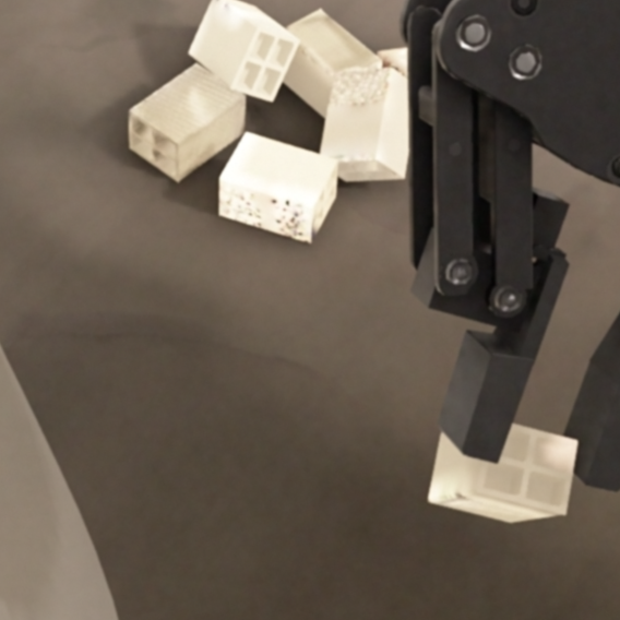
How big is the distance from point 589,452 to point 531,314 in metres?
0.029

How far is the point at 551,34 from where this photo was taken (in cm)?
33.6

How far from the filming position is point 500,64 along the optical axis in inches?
13.19

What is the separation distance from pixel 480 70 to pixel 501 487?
0.079 m

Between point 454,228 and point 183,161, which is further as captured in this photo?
point 183,161

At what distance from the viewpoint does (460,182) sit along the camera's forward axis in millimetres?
344

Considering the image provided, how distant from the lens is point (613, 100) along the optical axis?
0.341 metres

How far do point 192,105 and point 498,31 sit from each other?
189 mm

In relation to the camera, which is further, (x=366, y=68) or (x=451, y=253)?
(x=366, y=68)

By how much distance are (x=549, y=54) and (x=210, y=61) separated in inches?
7.92

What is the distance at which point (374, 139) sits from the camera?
0.499 m

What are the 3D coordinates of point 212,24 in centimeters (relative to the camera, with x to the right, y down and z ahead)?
(-2.5, -7.3, 52.8)

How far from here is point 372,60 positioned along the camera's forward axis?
20.50 inches

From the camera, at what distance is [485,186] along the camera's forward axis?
35.7 cm

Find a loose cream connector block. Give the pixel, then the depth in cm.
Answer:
(186, 138), 50.6 cm

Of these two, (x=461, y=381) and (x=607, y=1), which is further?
(x=461, y=381)

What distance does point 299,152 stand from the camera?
0.504 m

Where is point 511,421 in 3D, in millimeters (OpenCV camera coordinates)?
(35, 19, 358)
